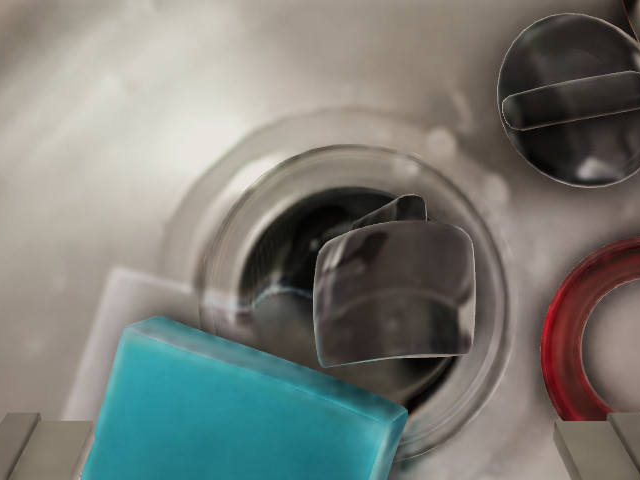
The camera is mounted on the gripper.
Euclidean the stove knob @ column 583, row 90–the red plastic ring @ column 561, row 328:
0.067 m
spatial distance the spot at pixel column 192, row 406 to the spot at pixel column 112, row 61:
0.104 m
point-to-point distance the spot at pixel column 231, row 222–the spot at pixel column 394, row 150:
0.055 m
